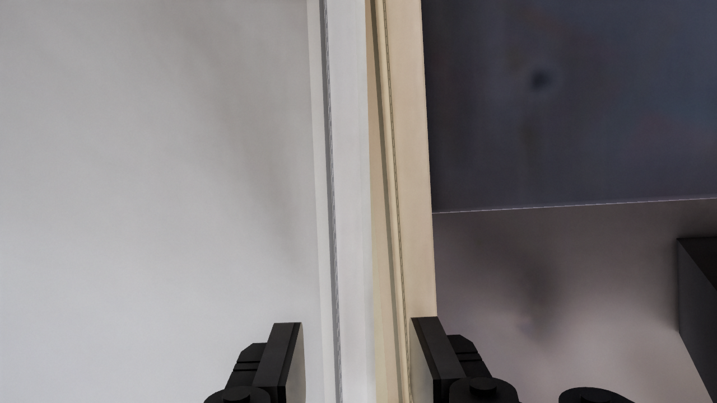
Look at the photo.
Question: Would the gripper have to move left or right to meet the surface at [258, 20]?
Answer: left

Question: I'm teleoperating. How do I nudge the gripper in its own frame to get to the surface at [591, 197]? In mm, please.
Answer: 67 to the right, then 36 up, then 30 forward

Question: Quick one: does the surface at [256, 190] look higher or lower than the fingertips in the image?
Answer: higher

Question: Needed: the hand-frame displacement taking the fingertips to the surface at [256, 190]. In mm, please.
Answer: 29 to the left, then 37 up, then 40 forward

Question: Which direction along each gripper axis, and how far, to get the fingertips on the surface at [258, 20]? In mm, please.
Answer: 27 to the left, then 85 up, then 38 forward

